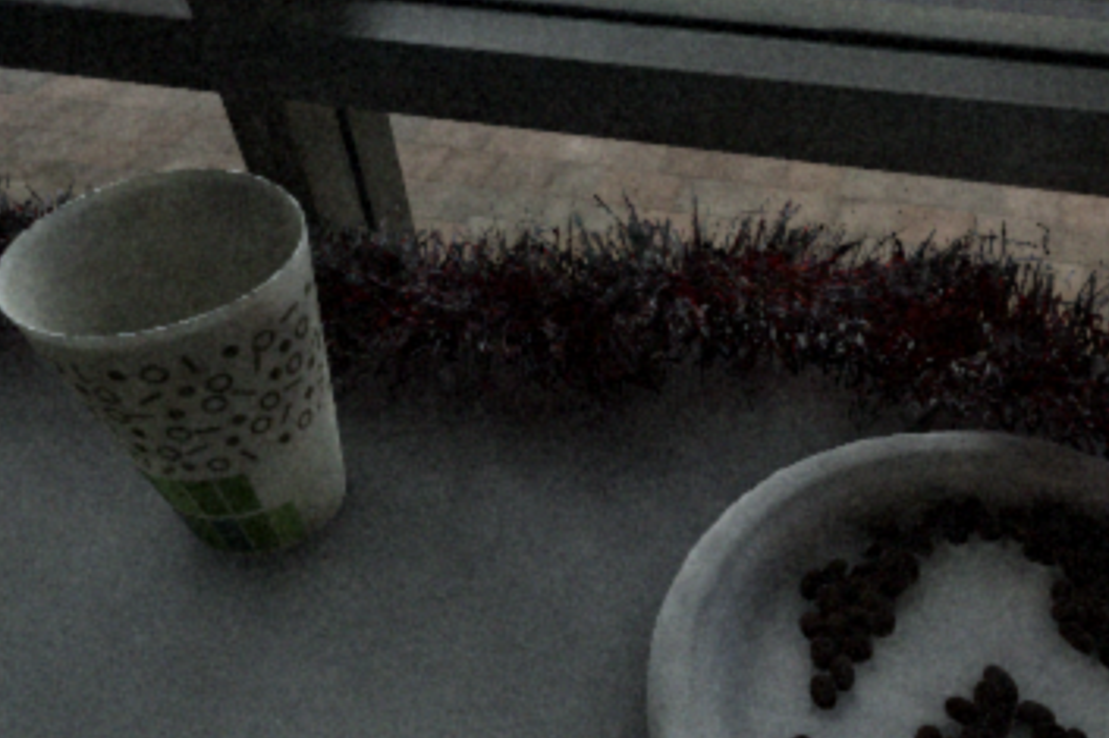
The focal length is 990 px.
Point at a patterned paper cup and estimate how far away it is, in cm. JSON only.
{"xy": [215, 422], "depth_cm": 30.3}
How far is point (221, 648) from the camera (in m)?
0.334
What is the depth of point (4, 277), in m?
0.292
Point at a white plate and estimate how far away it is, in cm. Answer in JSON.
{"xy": [1038, 563], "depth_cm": 35.2}
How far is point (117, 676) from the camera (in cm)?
32.7
